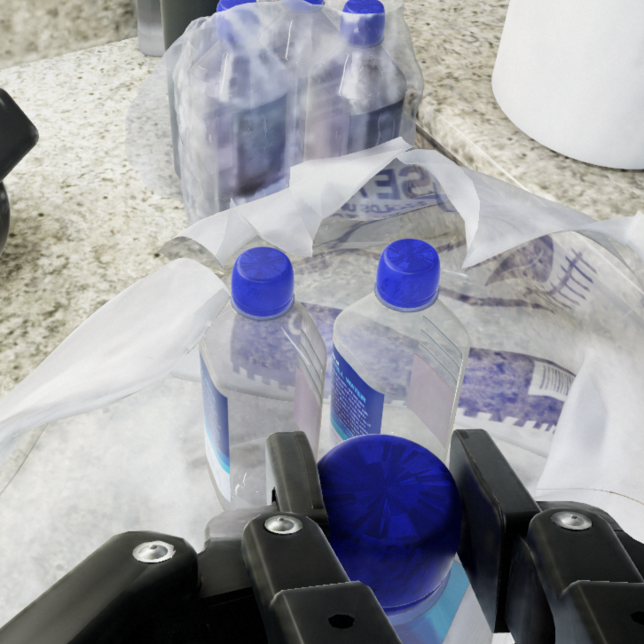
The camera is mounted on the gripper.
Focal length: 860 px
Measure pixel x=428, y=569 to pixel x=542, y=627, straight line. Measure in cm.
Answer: about 3.0 cm
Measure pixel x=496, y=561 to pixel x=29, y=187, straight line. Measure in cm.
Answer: about 69.6 cm
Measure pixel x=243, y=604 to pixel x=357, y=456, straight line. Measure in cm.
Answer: about 5.1 cm
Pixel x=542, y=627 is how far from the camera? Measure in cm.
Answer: about 12.3 cm
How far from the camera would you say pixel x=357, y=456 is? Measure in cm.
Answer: about 15.9 cm
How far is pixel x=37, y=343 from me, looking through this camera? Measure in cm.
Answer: about 61.7 cm
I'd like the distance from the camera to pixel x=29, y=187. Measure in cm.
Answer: about 75.0 cm
